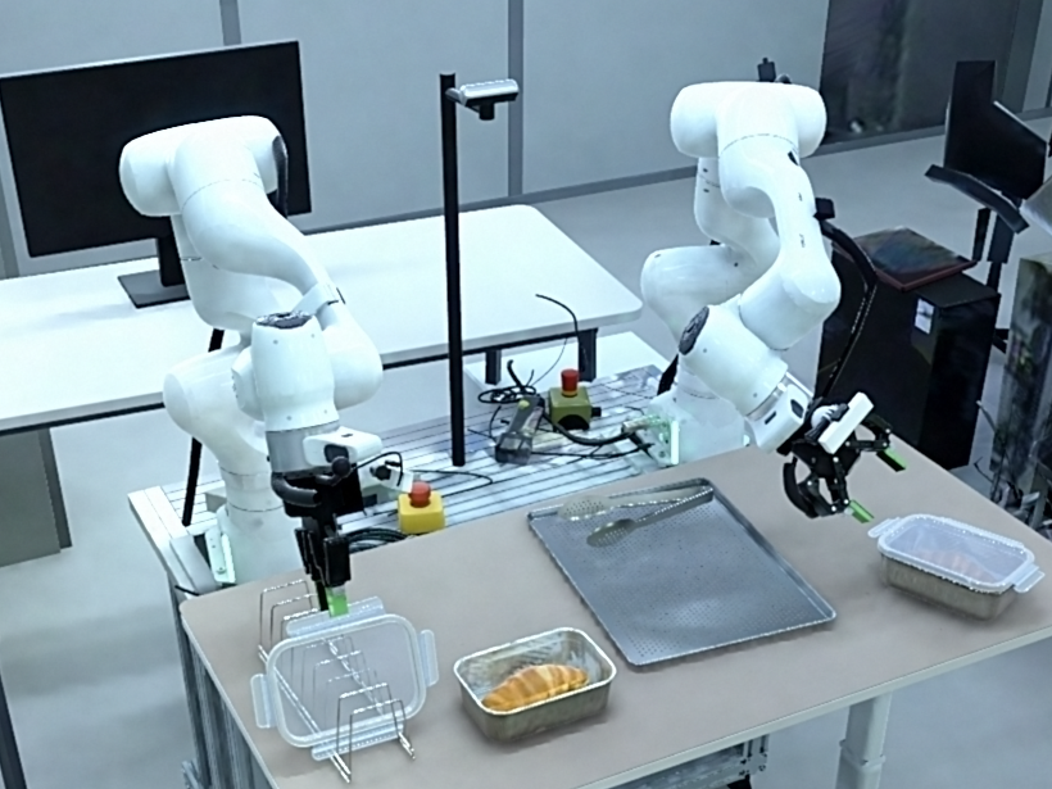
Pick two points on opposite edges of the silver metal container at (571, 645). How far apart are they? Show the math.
Real span ≈ 19.5 cm
Edges: (464, 705), (610, 661)
Span in the image = sqrt((610 - 464)^2 + (705 - 661)^2) = 152 px
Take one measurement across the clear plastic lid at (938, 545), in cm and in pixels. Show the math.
Real span ≈ 23.5 cm
Edges: (878, 525), (1039, 579)
Span in the image = sqrt((1039 - 878)^2 + (579 - 525)^2) = 170 px
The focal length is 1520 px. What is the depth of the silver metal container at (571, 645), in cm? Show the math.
Depth = focal length * real span / span in the image = 1520 * 19.5 / 152 = 195.0 cm
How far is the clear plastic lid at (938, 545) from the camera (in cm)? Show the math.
Depth = focal length * real span / span in the image = 1520 * 23.5 / 170 = 210.1 cm
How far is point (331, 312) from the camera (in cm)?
188.4
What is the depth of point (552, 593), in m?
2.163
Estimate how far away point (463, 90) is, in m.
2.207
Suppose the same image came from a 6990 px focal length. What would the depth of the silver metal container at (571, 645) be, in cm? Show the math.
Depth = focal length * real span / span in the image = 6990 * 19.5 / 152 = 896.7 cm
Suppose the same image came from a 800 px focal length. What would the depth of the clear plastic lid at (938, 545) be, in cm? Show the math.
Depth = focal length * real span / span in the image = 800 * 23.5 / 170 = 110.6 cm
